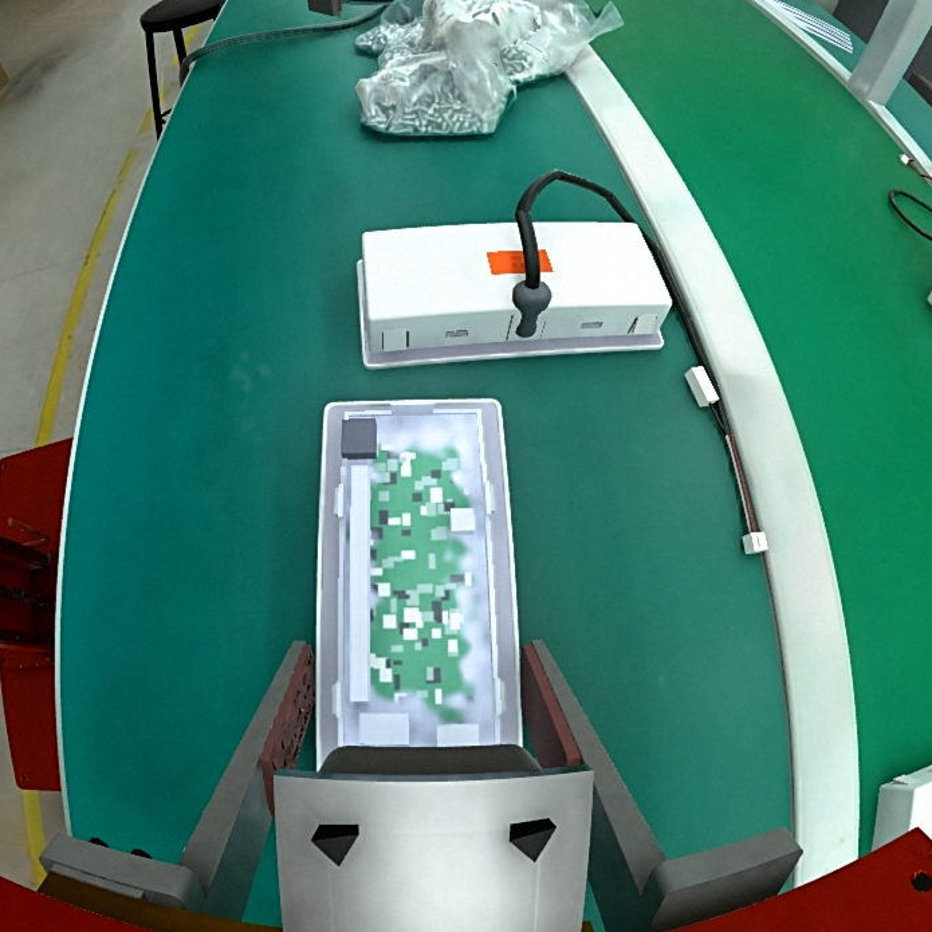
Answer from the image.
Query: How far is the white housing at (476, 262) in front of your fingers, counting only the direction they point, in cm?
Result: 8.0 cm.
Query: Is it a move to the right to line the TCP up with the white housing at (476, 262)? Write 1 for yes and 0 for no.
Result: 1
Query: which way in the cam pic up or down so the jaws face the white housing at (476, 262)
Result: Up.
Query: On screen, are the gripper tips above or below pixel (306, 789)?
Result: Above.
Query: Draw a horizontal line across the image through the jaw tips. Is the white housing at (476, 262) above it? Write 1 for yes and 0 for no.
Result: 1.
